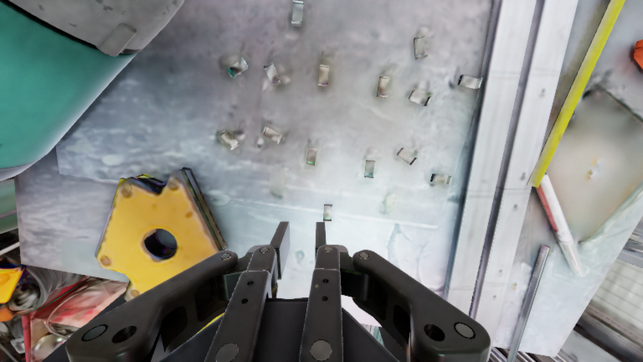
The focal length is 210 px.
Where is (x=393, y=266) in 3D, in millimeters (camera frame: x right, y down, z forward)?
(34, 40, 100)

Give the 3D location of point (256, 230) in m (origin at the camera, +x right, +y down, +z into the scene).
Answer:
(-0.063, 0.048, 0.208)

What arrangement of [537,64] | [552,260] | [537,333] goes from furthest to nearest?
[537,333], [552,260], [537,64]

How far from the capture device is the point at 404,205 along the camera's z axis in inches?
8.10

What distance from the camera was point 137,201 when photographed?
0.596ft

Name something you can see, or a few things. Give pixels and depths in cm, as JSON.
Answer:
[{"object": "long yellow strip", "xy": [597, 44], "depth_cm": 17.0}, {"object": "metal profile", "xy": [494, 109], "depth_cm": 17.7}, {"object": "thin metal rod", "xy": [538, 266], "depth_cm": 22.1}]

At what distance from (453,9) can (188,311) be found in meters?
0.261

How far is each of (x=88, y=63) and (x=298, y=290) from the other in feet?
0.768

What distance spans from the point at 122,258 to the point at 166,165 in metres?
0.093

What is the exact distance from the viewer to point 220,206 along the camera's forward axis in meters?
0.202

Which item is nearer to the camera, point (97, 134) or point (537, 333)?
point (97, 134)

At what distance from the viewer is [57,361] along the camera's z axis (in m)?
0.308

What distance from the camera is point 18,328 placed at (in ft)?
3.097

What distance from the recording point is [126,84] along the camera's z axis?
17.5cm

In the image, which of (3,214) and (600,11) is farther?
(3,214)

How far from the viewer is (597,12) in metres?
0.172

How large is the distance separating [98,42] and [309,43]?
128 millimetres

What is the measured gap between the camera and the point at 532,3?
0.160 metres
